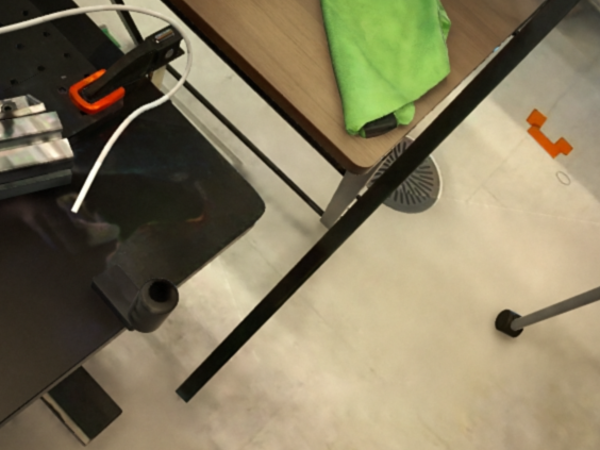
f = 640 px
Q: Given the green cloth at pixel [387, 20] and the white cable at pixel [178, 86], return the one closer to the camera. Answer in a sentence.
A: Between the green cloth at pixel [387, 20] and the white cable at pixel [178, 86], the one more in the foreground is the white cable.
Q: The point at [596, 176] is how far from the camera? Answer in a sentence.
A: In this image, the depth of the point at [596, 176] is roughly 1.83m.
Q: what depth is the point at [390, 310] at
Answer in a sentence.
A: Seen from the camera, the point at [390, 310] lies at a depth of 1.39m.
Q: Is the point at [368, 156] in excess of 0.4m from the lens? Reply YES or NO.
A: YES.
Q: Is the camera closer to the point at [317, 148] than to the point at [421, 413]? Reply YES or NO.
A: YES.
